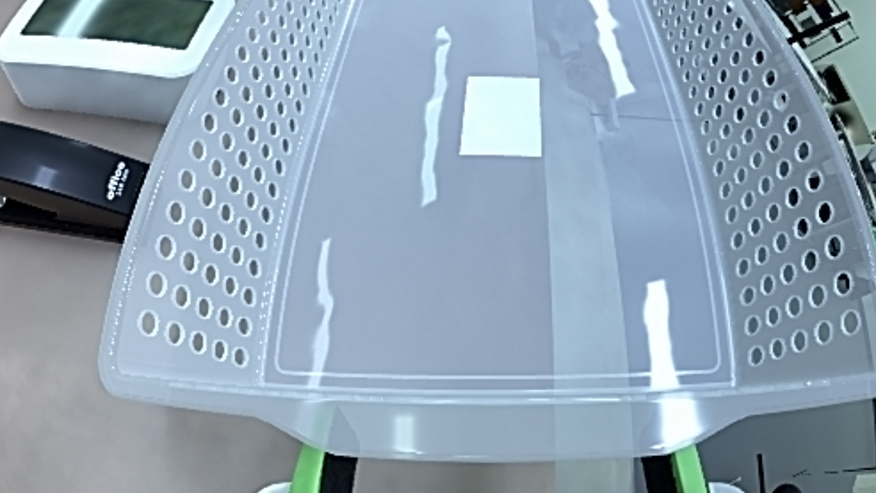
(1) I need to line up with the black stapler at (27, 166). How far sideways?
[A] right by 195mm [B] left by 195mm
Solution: [B]
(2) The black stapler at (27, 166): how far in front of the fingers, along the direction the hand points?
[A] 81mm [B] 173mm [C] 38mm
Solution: [C]
